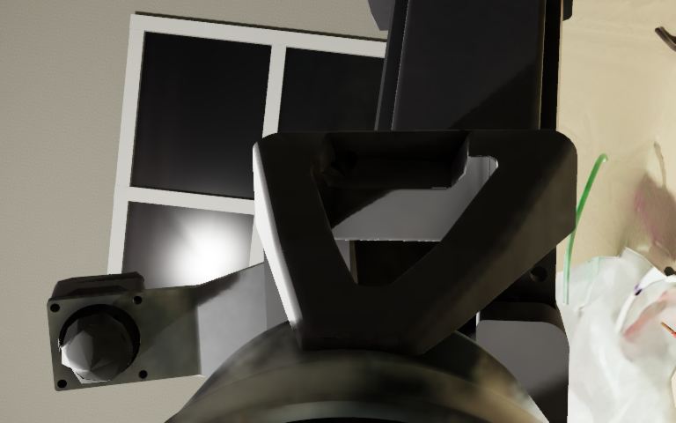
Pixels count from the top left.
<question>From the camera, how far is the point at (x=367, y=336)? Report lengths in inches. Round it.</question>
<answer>~4 inches</answer>
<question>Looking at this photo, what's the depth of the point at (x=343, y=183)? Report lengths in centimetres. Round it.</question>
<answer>~16 centimetres</answer>
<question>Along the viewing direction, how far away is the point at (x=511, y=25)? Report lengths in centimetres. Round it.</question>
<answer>~34 centimetres</answer>
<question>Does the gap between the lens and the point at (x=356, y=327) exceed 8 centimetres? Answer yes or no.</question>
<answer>Yes</answer>
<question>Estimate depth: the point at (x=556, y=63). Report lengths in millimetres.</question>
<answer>~336 millimetres</answer>
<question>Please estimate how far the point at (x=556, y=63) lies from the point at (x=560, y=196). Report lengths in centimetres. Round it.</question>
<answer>~20 centimetres</answer>
